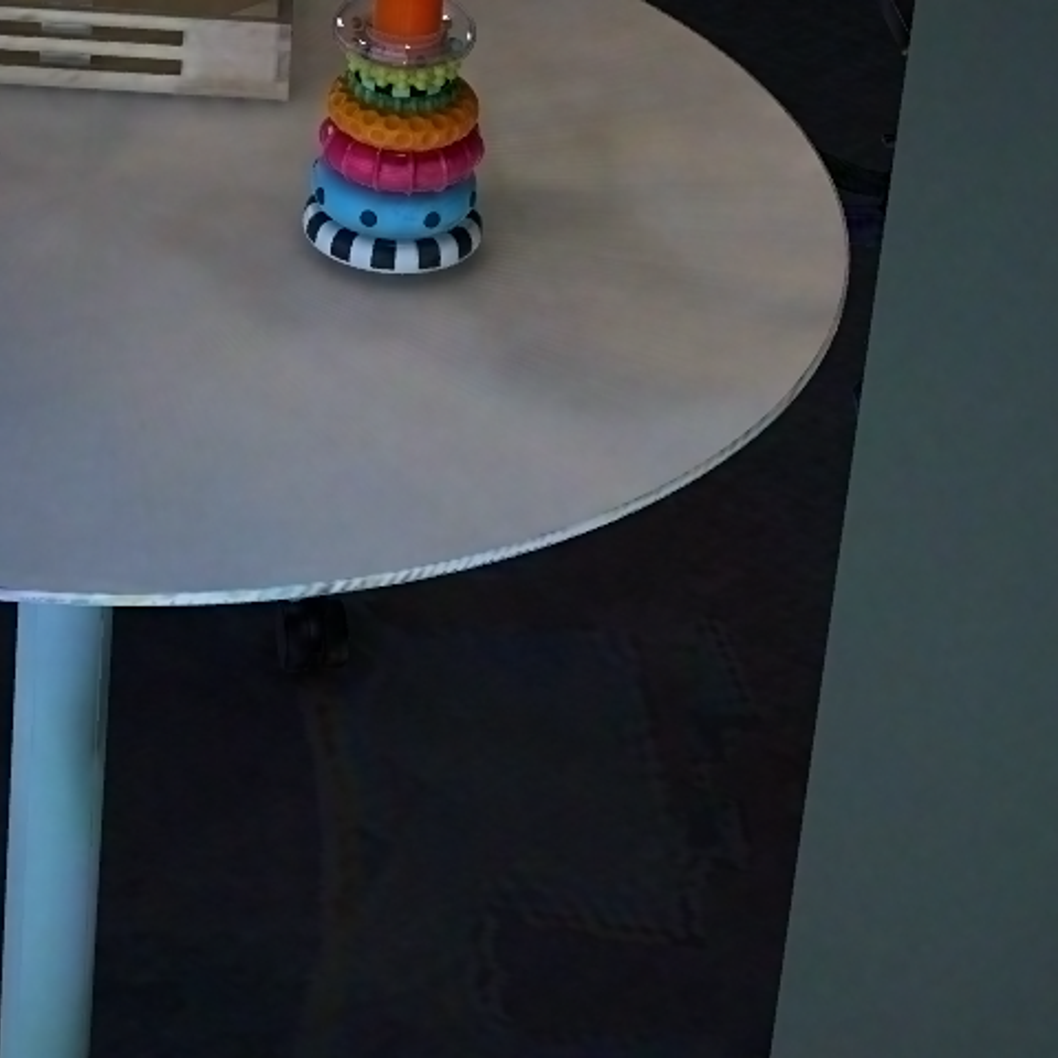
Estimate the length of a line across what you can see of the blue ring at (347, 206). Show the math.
True size ≈ 9.4 cm
Edges: (313, 190), (471, 208)
Size in the image = √((471 − 313)² + (208 − 190)²) = 159 px
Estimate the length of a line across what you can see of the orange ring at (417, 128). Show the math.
True size ≈ 8.7 cm
Edges: (328, 108), (477, 117)
Size in the image = √((477 − 328)² + (117 − 108)²) = 149 px
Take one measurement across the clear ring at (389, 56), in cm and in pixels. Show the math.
True size ≈ 8.2 cm
Edges: (333, 37), (475, 37)
Size in the image = 475 − 333 = 142 px
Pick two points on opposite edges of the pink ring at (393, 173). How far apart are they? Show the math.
True size ≈ 9.1 cm
Edges: (324, 154), (480, 161)
Size in the image = √((480 − 324)² + (161 − 154)²) = 156 px
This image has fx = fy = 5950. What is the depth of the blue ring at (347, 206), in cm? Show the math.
Distance = focal length × true size ÷ size in the image = 5950 × 9.4 ÷ 159 = 351.8 cm
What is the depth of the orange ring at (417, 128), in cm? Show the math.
Distance = focal length × true size ÷ size in the image = 5950 × 8.7 ÷ 149 = 347.4 cm
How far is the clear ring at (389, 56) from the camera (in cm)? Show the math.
Distance = focal length × true size ÷ size in the image = 5950 × 8.2 ÷ 142 = 343.6 cm
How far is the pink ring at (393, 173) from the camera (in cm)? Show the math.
Distance = focal length × true size ÷ size in the image = 5950 × 9.1 ÷ 156 = 347.1 cm
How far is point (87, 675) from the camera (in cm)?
371.4
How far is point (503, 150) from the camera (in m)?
3.65
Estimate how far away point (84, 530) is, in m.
3.23
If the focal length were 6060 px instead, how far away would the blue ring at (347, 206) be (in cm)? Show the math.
Distance = focal length × true size ÷ size in the image = 6060 × 9.4 ÷ 159 = 358.3 cm
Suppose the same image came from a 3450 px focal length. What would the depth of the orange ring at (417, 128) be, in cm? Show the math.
Distance = focal length × true size ÷ size in the image = 3450 × 8.7 ÷ 149 = 201.4 cm
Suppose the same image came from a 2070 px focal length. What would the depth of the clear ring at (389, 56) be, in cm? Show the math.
Distance = focal length × true size ÷ size in the image = 2070 × 8.2 ÷ 142 = 119.5 cm
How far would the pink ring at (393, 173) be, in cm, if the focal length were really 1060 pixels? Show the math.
Distance = focal length × true size ÷ size in the image = 1060 × 9.1 ÷ 156 = 61.8 cm
